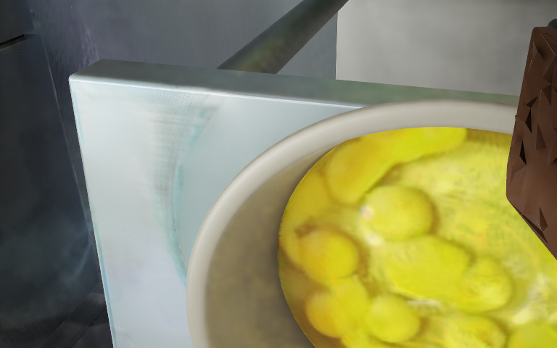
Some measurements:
Q: gripper to the spot at 460,138 move?? left right up down fwd back
A: right: 11.0 centimeters, then down: 8.8 centimeters, then forward: 18.9 centimeters
Q: The spot at 119,263: how do the jaws need to move on all three axes to get there?
A: left: 8.1 centimeters, then down: 22.1 centimeters, then forward: 28.9 centimeters
Q: How deep is the spot at 162,110 relative to the fingertips, in the gripper's pointing direction?
A: 27.2 centimeters
